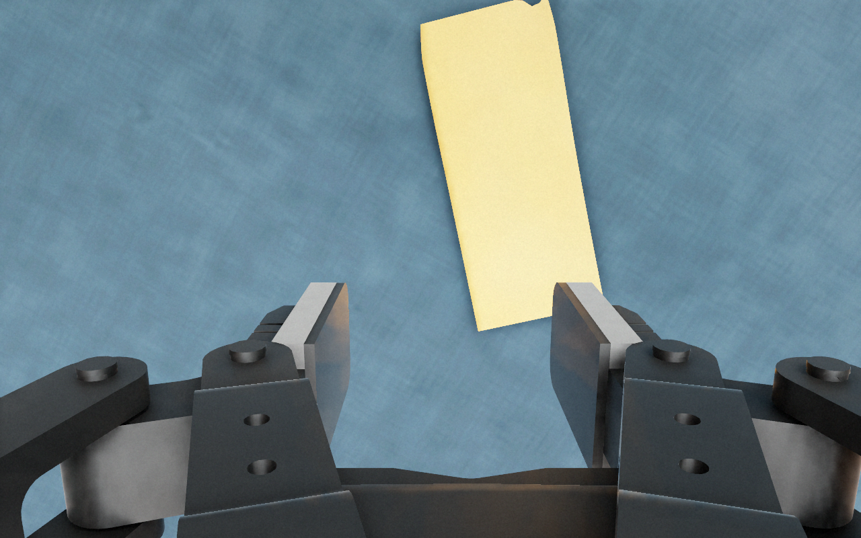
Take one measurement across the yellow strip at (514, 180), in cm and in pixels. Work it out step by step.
Actual size ≈ 10.3 cm
Endpoints: (481, 8), (541, 317)
Size in pixels = √((541 − 481)² + (317 − 8)²) = 315 px
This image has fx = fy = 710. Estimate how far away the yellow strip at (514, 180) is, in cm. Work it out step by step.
Depth = focal length × actual size ÷ size in pixels = 710 × 10.3 ÷ 315 = 23.2 cm
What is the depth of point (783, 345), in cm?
24.4
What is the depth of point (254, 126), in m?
0.235
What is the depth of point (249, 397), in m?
0.073
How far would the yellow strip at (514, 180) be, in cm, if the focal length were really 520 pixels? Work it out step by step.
Depth = focal length × actual size ÷ size in pixels = 520 × 10.3 ÷ 315 = 17.0 cm
